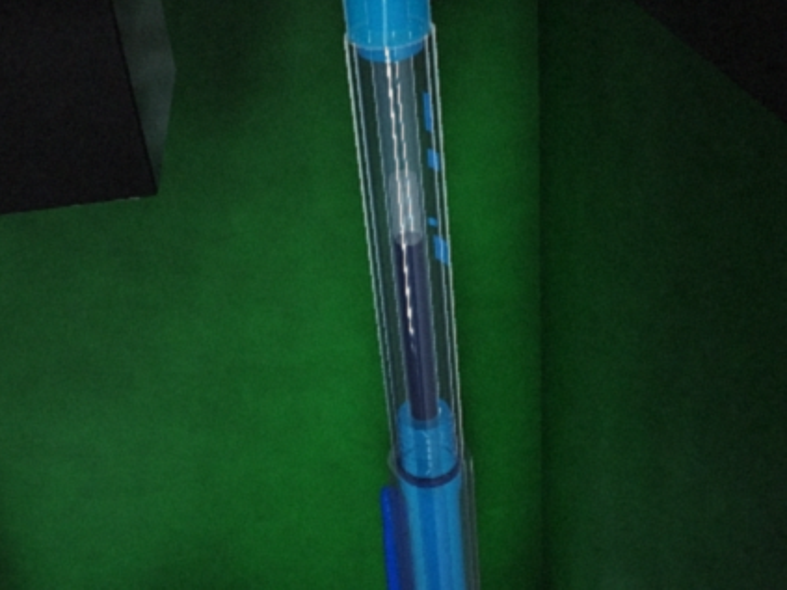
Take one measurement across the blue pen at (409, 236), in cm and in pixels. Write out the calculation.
True span ≈ 1.0 cm
Opposite edges: (368, 240), (448, 234)
Span in the image = √((448 − 368)² + (240 − 234)²) = 80 px
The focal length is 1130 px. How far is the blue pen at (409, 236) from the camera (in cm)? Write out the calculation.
Depth = focal length × true span / span in the image = 1130 × 1.0 / 80 = 14.1 cm
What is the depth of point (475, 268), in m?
0.162
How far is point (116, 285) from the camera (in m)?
0.162
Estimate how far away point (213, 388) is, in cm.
17.3
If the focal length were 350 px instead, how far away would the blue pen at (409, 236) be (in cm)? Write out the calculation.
Depth = focal length × true span / span in the image = 350 × 1.0 / 80 = 4.4 cm
